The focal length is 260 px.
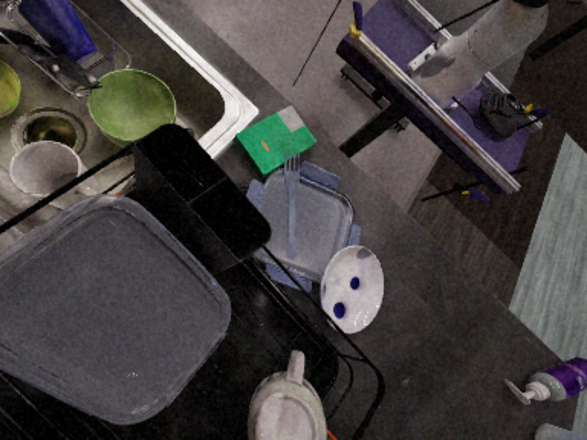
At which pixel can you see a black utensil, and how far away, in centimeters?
(64, 74), 38.2 centimeters

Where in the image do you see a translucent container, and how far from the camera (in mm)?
(84, 338), 204 mm

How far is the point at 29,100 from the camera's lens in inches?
16.61

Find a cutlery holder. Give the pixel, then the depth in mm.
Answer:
(168, 207), 257 mm

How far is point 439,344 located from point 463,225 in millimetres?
1664

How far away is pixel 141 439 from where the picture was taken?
287 millimetres

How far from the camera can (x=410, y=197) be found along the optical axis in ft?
5.837

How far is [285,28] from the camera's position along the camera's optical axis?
168.2cm

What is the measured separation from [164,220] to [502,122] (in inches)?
38.14

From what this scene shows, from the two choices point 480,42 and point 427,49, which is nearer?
point 480,42

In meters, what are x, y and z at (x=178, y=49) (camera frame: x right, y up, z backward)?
(-0.207, 0.300, -0.425)

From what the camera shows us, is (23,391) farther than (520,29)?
No

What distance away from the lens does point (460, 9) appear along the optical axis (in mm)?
1019

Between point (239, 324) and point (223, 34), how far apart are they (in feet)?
5.667

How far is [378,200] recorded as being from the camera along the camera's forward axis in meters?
0.530

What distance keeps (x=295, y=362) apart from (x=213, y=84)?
45.2cm

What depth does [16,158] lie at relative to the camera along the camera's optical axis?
31.6 cm

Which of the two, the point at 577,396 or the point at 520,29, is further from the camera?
the point at 577,396

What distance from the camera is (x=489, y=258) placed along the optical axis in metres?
1.945

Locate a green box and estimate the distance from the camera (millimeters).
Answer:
(262,136), 430 millimeters

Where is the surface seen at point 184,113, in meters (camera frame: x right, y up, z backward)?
(-0.244, 0.233, -0.531)
